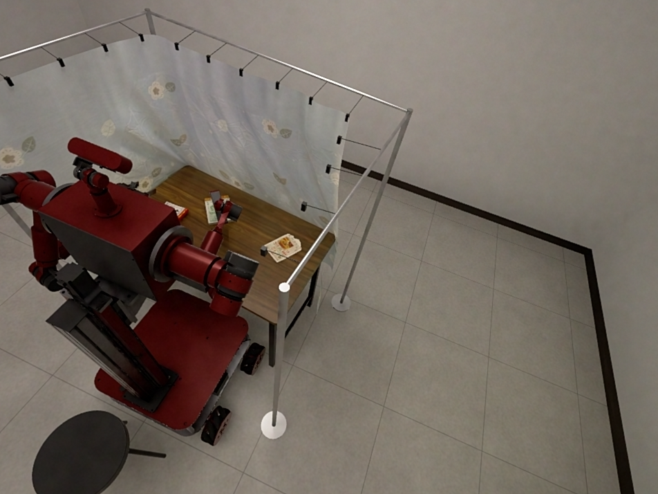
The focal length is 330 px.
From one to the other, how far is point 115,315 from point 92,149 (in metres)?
0.502

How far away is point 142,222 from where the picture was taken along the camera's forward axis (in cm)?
92.2

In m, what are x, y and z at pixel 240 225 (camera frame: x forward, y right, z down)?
(1.749, -0.462, -0.110)

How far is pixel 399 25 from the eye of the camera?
2325mm

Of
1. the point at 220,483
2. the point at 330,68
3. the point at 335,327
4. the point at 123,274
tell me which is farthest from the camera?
the point at 330,68

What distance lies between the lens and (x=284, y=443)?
5.958 feet

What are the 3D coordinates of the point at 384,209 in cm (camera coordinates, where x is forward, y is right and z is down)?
(305.6, 50.9, -33.5)

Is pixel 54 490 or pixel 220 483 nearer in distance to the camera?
pixel 54 490

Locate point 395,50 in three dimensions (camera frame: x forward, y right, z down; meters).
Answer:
(2.440, 0.487, -1.430)

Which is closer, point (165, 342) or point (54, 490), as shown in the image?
point (54, 490)

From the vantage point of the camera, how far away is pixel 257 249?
5.486ft

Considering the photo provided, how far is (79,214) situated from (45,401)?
1.510m

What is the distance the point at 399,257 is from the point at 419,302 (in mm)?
423

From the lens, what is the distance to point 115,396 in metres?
1.532

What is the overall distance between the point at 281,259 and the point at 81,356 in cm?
136.6

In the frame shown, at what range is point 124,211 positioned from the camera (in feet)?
3.073

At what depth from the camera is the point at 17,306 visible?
80.73 inches

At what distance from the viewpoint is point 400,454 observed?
186.4 centimetres

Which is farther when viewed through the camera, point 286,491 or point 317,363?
point 317,363

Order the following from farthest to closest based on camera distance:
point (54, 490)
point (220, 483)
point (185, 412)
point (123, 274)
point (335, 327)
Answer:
point (335, 327), point (220, 483), point (185, 412), point (54, 490), point (123, 274)

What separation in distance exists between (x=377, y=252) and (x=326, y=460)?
1.499 metres

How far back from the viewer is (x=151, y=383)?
1.502 m

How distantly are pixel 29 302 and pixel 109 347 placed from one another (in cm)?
150.8
